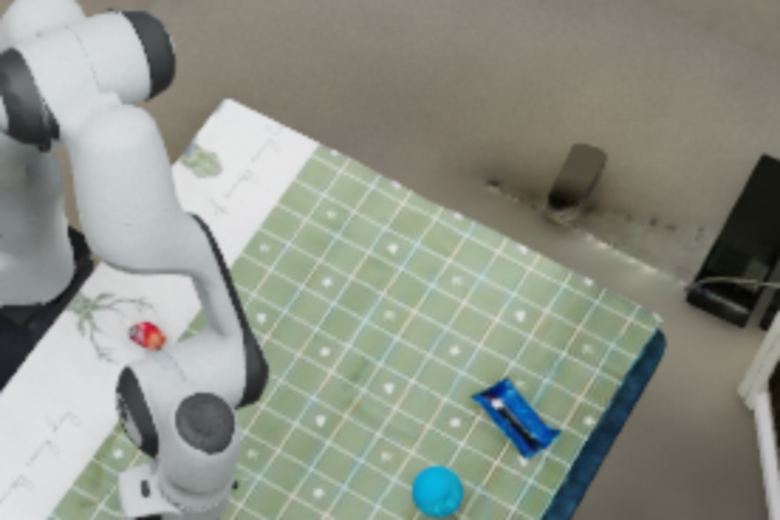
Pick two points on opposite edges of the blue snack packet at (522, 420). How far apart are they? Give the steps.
Actual size ≈ 10.9 cm
Edges: (493, 384), (545, 448)
Size in the image = √((545 − 493)² + (448 − 384)²) = 82 px
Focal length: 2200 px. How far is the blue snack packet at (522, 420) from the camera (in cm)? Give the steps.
Distance = focal length × actual size / size in the image = 2200 × 10.9 / 82 = 292.4 cm
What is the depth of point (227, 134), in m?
3.167
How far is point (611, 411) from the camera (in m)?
2.917
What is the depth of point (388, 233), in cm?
307.4
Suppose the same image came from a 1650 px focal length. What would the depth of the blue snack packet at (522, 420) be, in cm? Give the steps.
Distance = focal length × actual size / size in the image = 1650 × 10.9 / 82 = 219.3 cm
